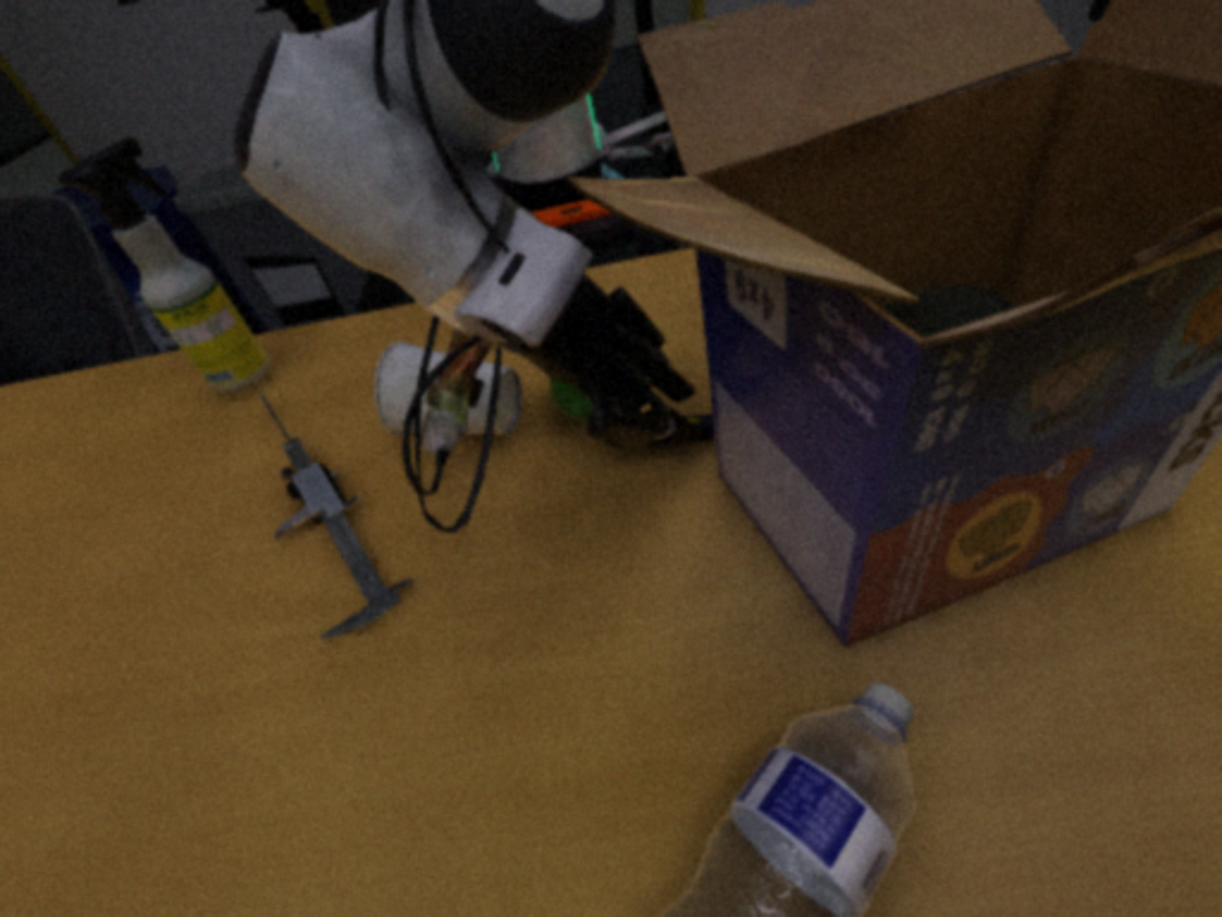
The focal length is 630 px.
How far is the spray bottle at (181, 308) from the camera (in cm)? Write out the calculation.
Physical span: about 6.8 cm
Edges: (162, 324), (217, 281)
Span in the image = sqrt((217 - 162)^2 + (324 - 281)^2) = 70 px
Distance = focal length * physical span / span in the image = 630 * 6.8 / 70 = 61.2 cm
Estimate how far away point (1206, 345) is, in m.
0.29
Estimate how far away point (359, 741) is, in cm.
39.4
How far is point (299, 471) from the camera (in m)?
0.57
